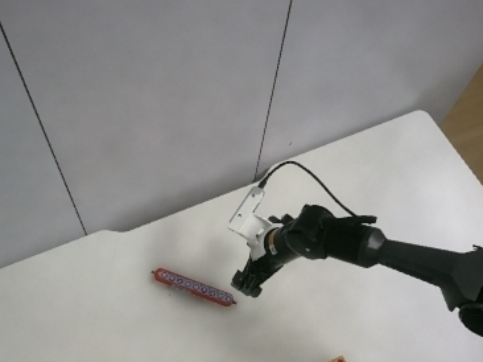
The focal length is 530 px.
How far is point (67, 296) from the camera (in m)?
1.068
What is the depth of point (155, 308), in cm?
105.6
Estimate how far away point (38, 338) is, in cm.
103.5
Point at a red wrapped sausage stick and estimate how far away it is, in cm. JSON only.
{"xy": [209, 292], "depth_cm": 103.9}
